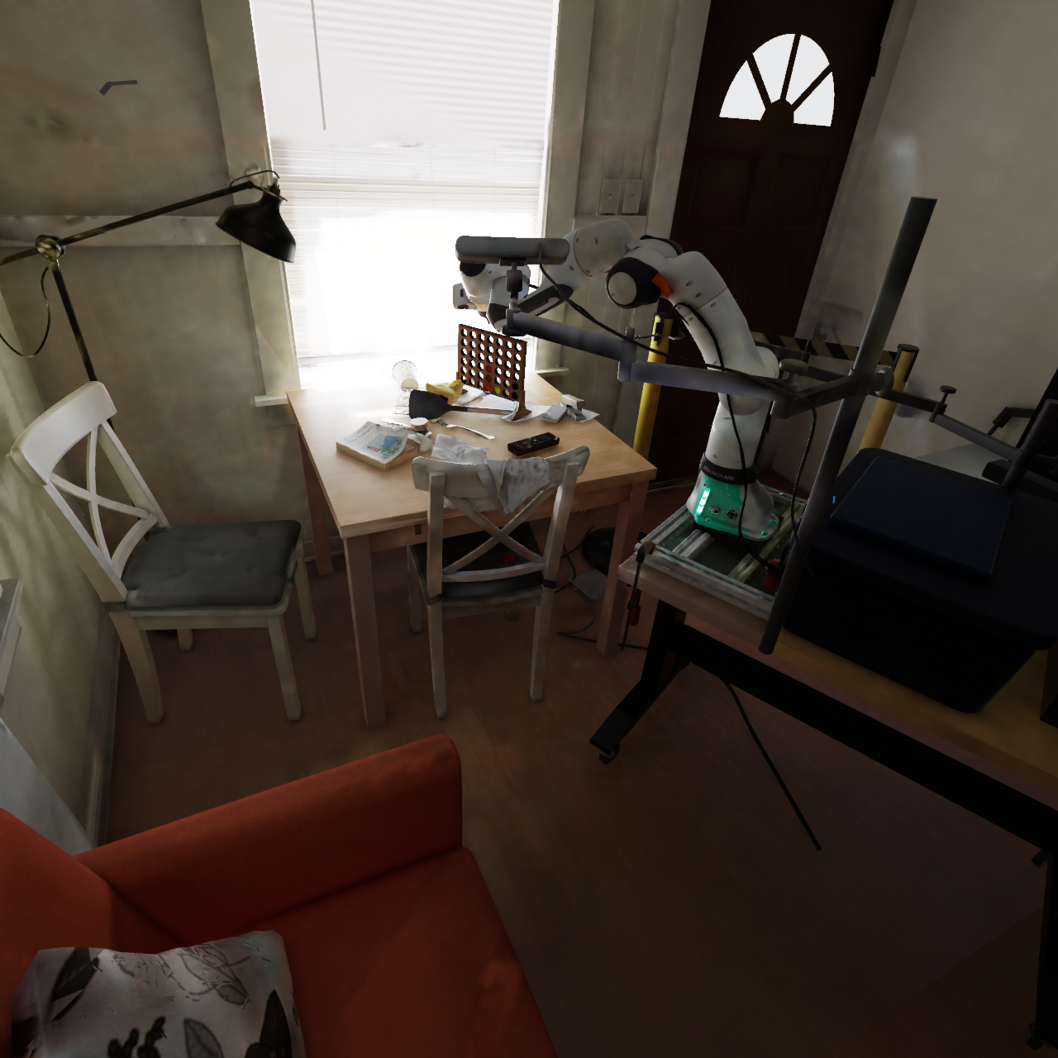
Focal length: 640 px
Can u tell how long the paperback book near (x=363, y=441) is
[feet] 0.7
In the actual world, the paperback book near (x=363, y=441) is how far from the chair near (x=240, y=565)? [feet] 1.6
